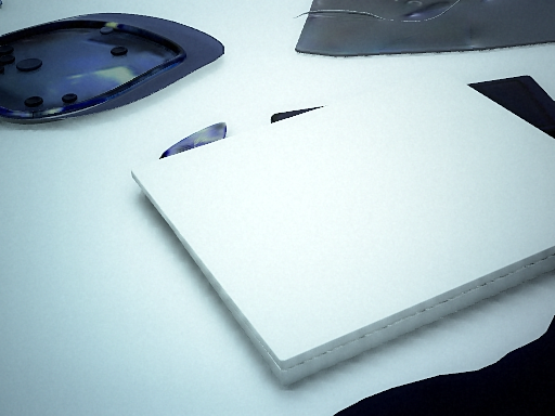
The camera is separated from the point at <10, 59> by 69.0 cm.
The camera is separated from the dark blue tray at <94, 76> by 66.2 cm.
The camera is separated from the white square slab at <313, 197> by 49.6 cm.
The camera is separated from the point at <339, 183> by 50.5 cm.
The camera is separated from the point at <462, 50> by 65.8 cm.
